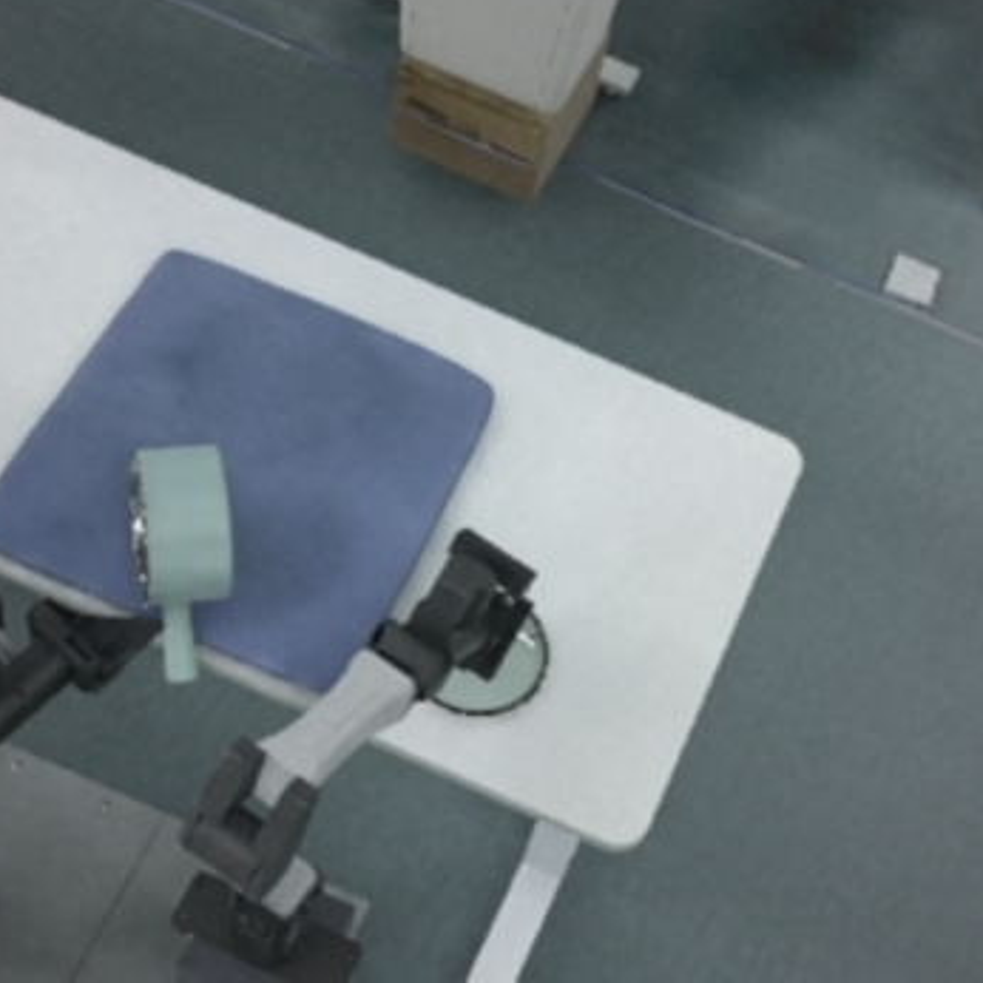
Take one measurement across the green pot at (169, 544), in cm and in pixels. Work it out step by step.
Physical size: about 25.2 cm
Edges: (174, 449), (195, 678)
Size in the image = sqrt((195 - 174)^2 + (678 - 449)^2) = 230 px
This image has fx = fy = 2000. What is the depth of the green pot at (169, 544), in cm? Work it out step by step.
Depth = focal length * physical size / size in the image = 2000 * 25.2 / 230 = 219.1 cm
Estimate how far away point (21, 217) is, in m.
2.464
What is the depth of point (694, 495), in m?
2.410
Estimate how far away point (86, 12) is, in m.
3.687
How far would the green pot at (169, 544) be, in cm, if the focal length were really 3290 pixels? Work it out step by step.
Depth = focal length * physical size / size in the image = 3290 * 25.2 / 230 = 360.5 cm
